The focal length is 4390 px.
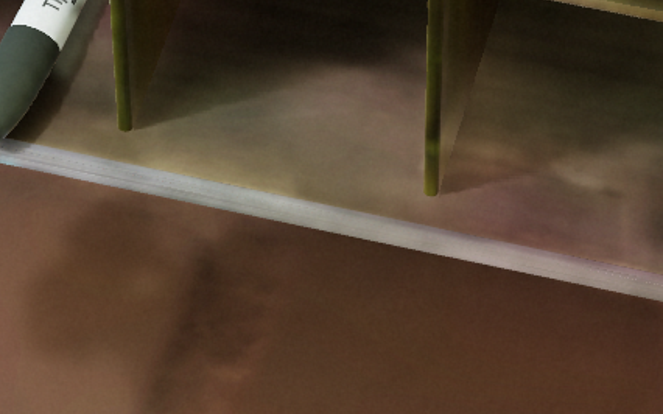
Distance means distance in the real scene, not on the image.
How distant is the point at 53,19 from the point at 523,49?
18.2cm

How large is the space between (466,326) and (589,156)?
9.0 cm

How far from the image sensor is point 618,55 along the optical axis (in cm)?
169.7

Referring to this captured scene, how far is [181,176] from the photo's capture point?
1.660 meters

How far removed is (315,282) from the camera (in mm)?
1636

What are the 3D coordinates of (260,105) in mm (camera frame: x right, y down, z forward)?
(-27, -39, 1682)

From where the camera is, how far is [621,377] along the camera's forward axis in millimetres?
1608

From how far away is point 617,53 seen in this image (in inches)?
66.83

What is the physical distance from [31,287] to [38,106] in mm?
83

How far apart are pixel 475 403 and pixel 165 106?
0.179 meters

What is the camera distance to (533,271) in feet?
5.371

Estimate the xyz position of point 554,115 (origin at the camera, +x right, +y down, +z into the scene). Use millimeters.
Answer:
(85, -35, 1678)

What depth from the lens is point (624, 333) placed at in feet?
5.317

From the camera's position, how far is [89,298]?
5.352 ft

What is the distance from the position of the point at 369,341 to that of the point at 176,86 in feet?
0.457

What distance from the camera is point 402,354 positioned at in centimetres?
161.5

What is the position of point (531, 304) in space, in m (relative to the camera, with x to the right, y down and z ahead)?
(0.074, 0.036, 1.629)
